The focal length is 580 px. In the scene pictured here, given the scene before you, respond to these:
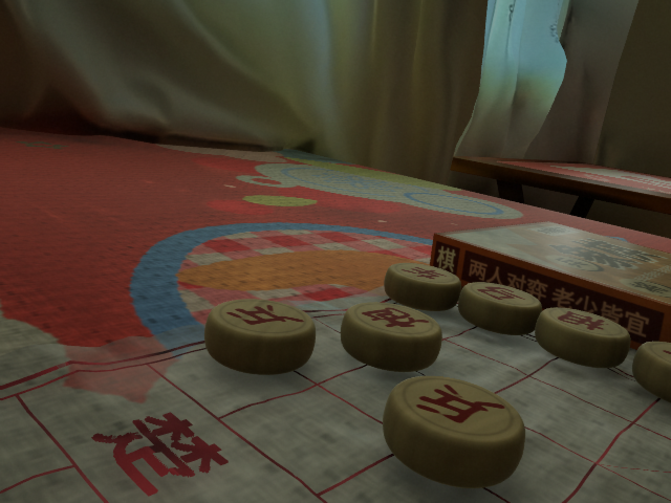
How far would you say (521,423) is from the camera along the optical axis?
11.6cm

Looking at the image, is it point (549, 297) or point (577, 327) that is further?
point (549, 297)

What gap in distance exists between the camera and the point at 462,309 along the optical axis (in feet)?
0.667

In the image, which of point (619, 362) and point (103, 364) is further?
point (619, 362)

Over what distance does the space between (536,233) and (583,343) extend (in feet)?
0.459

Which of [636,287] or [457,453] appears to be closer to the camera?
[457,453]

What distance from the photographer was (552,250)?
0.266m

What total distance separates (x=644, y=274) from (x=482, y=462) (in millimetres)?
178

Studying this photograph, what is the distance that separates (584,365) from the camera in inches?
7.04

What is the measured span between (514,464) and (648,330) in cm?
12.4

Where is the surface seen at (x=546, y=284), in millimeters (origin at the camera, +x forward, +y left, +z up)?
(231, -84, -13)

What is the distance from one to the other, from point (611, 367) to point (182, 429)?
0.132m

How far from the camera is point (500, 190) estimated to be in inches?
45.01

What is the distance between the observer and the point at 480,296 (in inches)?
7.83

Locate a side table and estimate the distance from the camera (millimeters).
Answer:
(587, 191), 940 millimeters

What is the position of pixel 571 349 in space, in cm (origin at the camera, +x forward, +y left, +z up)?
(17.8, -7.3, -3.0)

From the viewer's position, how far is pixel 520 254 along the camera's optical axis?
24.9cm

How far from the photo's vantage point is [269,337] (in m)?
0.139
